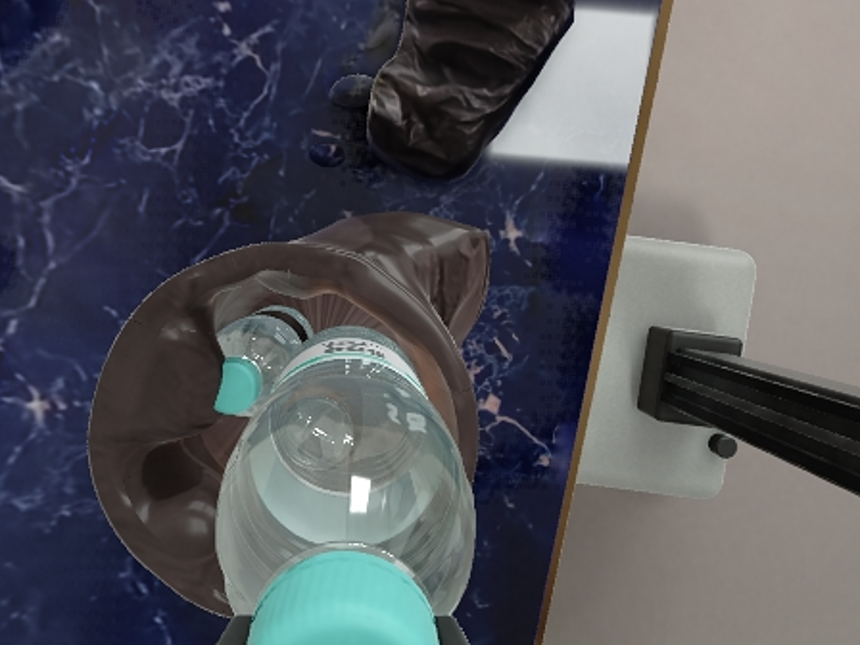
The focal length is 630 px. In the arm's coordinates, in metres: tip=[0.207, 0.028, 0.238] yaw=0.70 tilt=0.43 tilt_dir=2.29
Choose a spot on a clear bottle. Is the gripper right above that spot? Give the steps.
Clear bottle: pixel (333, 469)
Where the gripper would land: (355, 397)
Offset right in the picture ≈ -0.003 m
Offset up in the picture ≈ 0.023 m, ignoring height (the point only appears below the landing spot because of the viewpoint)
Picture right, in the arm's axes = (cos(yaw), sin(yaw)) = (cos(0.70), sin(0.70)) = (0.765, 0.644)
Picture up, in the arm's axes = (-sin(yaw), cos(yaw)) = (-0.644, 0.765)
Move = offset right × picture right + offset up × picture up = -0.003 × (0.765, 0.644) + 0.023 × (-0.644, 0.765) = (-0.017, 0.016) m
Target = tip + move = (0.207, 0.028) + (-0.017, 0.016) = (0.190, 0.044) m
Distance to move = √((-0.017)² + 0.016²) = 0.023 m
Lined up (within 0.02 m)? 0.023 ≥ 0.02, so no
